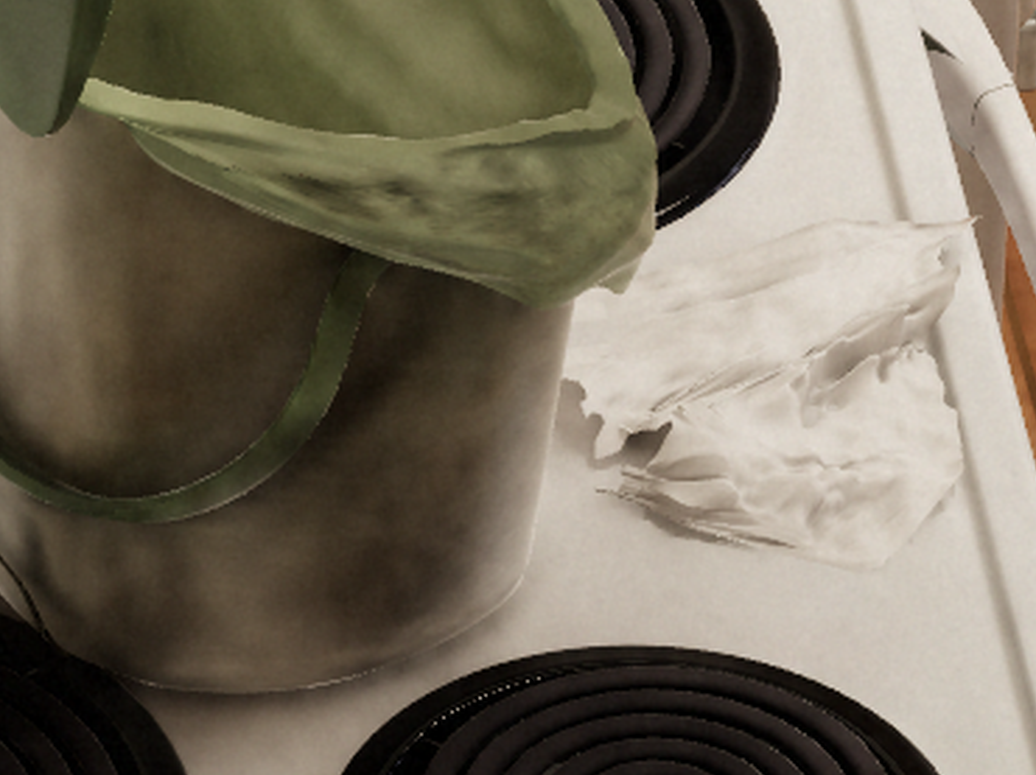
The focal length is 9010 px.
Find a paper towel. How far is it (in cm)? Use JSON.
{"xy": [883, 292], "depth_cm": 288.7}
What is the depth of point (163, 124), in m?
2.589
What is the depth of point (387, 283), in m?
2.641
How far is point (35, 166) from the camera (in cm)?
264.2
